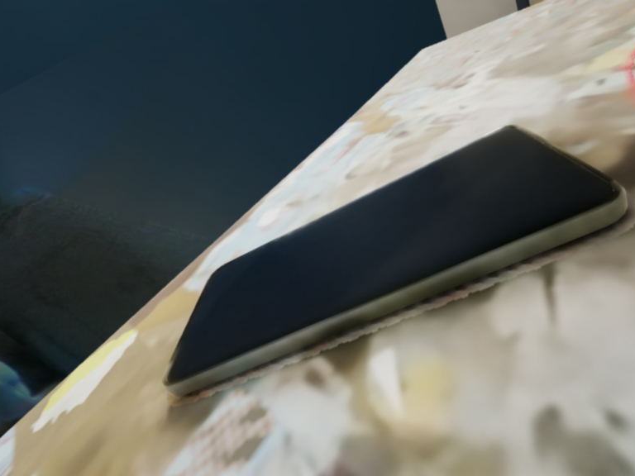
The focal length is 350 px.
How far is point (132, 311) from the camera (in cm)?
88.6
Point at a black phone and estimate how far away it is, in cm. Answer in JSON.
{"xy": [559, 201], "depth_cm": 10.3}
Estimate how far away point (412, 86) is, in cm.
30.4
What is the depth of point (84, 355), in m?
0.85
